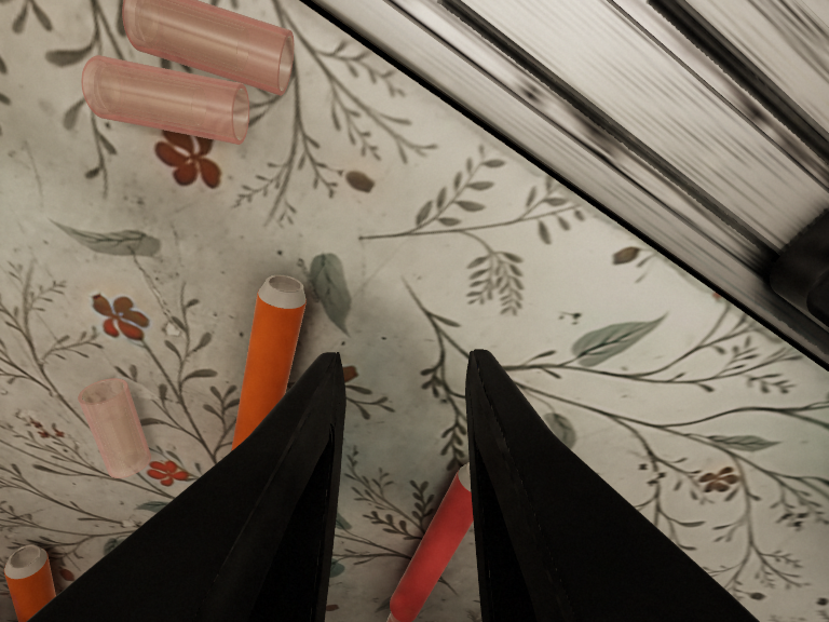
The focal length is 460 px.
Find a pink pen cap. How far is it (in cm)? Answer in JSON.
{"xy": [117, 442], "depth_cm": 16.3}
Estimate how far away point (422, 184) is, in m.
0.137
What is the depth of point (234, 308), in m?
0.156
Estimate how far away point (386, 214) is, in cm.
14.1
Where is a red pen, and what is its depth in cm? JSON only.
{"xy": [448, 527], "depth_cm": 18.8}
